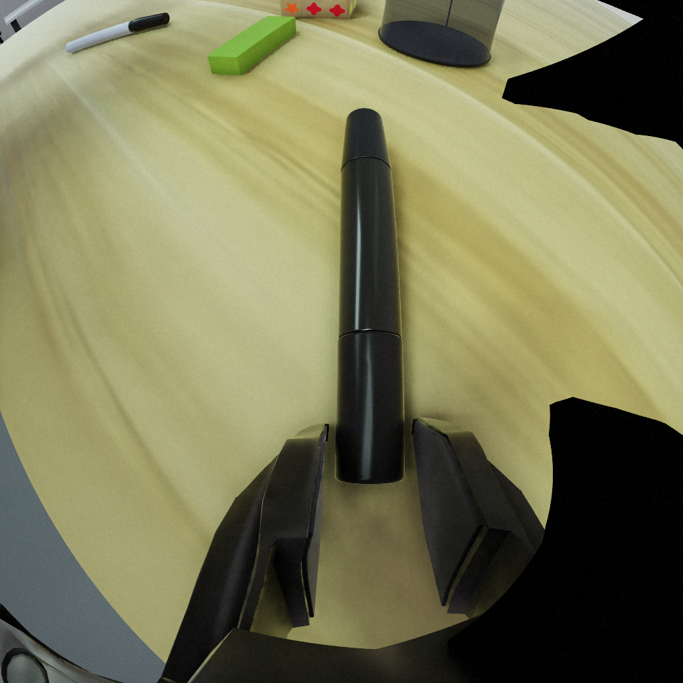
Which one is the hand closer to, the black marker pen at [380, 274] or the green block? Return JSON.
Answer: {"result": "black marker pen"}
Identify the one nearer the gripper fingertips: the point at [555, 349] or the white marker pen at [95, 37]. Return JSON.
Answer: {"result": "point at [555, 349]"}
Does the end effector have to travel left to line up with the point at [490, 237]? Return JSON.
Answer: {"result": false}
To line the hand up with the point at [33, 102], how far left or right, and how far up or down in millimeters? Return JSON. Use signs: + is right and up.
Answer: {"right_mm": -295, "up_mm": 206}
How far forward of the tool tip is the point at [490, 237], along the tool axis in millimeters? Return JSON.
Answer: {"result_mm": 50}
